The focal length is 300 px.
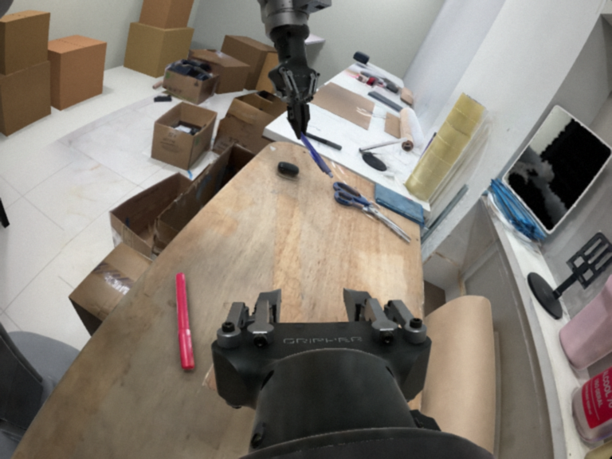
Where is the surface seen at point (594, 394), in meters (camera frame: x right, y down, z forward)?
(0.301, 0.172, 0.175)

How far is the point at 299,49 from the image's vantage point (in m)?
0.435

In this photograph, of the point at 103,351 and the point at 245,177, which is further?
the point at 245,177

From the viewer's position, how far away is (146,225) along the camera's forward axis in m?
1.472

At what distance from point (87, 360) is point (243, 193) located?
411 millimetres

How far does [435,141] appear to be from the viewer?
2.557 ft

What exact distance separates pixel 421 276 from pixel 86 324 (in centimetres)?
91.9

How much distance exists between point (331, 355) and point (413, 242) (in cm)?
65.6

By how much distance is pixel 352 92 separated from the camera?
156.1 centimetres

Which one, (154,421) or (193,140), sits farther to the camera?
(193,140)

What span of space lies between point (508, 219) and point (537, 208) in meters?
0.066

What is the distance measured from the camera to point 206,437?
0.264m

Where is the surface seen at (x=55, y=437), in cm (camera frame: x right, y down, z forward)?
(-26.4, 21.8, 18.3)

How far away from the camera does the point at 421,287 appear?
585 mm

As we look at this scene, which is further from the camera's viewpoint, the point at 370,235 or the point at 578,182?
the point at 370,235

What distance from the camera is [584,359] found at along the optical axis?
23.8 cm

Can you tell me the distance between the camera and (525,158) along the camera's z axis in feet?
1.595
